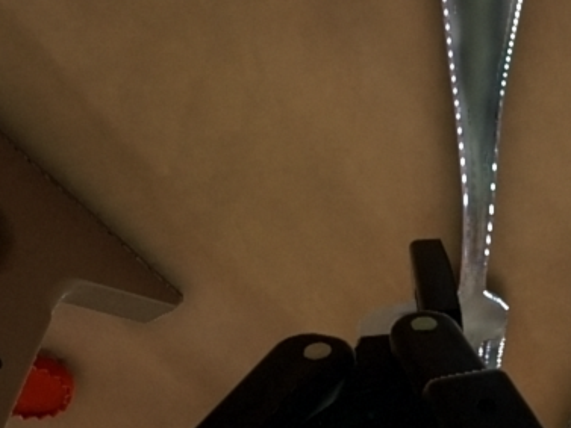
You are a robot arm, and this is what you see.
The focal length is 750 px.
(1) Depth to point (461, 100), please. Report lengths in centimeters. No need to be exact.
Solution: about 19 centimeters
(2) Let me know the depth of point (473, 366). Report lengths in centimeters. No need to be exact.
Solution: about 11 centimeters
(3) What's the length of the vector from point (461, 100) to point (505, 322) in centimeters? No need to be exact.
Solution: about 9 centimeters
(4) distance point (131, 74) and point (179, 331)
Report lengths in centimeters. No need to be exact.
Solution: about 10 centimeters
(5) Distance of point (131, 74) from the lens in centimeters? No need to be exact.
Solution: about 20 centimeters
